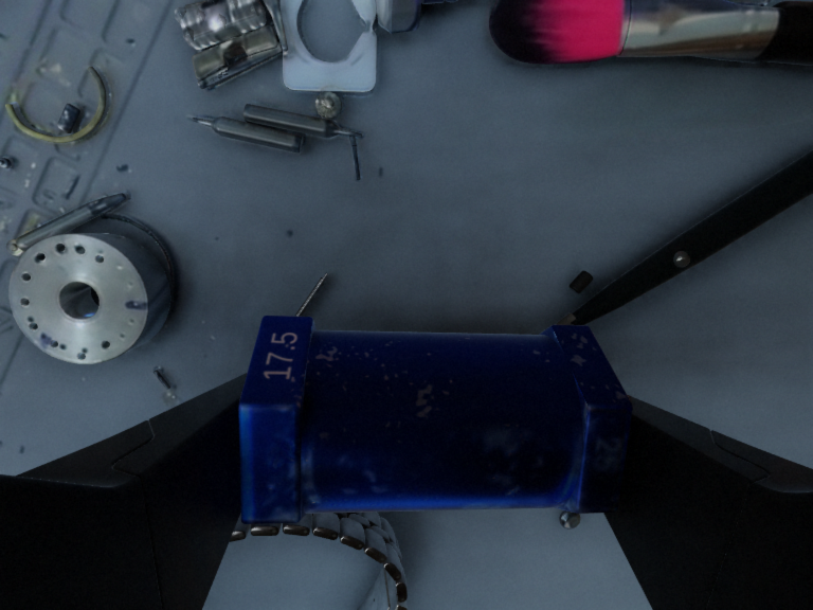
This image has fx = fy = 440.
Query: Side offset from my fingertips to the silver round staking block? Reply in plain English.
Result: Close to 0.075 m left.
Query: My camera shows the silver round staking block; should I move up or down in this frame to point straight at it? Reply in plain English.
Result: The answer is up.
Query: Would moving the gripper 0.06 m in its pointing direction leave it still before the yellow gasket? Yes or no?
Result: No.
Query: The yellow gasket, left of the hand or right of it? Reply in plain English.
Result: Left.
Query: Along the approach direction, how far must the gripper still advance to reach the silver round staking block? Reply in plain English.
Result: About 0.007 m.
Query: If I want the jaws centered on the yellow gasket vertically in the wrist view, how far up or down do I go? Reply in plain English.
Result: A correction of 0.068 m up.
